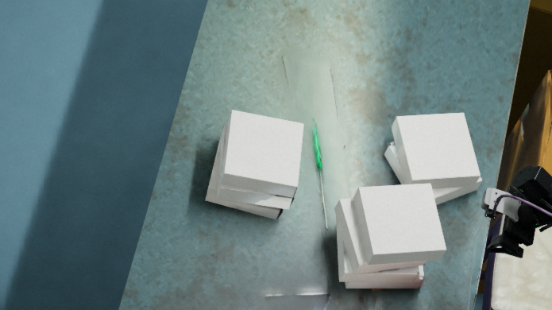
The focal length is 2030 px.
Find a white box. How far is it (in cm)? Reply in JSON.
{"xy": [448, 136], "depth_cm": 464.6}
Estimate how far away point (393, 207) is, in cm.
439.9
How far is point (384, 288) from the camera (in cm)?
452.9
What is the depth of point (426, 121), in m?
4.653
